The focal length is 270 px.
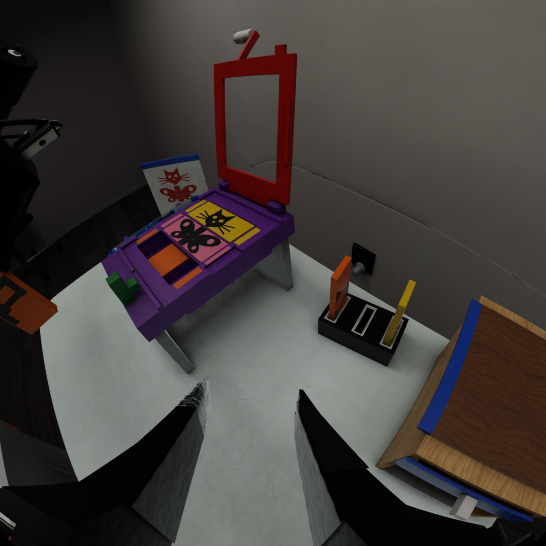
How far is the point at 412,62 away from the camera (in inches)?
14.52

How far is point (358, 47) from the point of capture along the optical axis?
1.404ft

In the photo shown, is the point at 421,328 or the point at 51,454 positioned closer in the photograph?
the point at 421,328

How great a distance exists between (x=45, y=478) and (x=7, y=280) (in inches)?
20.95

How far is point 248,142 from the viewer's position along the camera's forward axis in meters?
0.98

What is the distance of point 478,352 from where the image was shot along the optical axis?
0.15 m

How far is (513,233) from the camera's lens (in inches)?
15.55

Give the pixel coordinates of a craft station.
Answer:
(143, 265)

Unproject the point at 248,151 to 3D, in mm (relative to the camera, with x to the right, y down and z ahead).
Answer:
(-98, -486, 1015)

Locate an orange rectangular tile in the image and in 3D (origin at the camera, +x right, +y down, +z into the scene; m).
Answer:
[14, 299], at (-0.172, 0.017, 0.123)

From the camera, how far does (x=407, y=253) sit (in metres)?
0.68

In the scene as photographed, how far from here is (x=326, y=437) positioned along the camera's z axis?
0.07 meters

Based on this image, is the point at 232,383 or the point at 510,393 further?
the point at 232,383

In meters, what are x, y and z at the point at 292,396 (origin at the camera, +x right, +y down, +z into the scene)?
(0.021, 0.132, 0.270)

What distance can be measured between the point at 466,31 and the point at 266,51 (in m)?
0.56

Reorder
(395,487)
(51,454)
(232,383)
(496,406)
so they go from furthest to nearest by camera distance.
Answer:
1. (51,454)
2. (232,383)
3. (395,487)
4. (496,406)

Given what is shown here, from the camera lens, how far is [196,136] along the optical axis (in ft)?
4.30

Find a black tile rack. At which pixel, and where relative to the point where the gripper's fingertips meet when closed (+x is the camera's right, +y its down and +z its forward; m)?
(359, 316), offset (0.105, -0.002, 0.190)

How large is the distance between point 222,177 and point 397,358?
313mm

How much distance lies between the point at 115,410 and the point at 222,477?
160mm
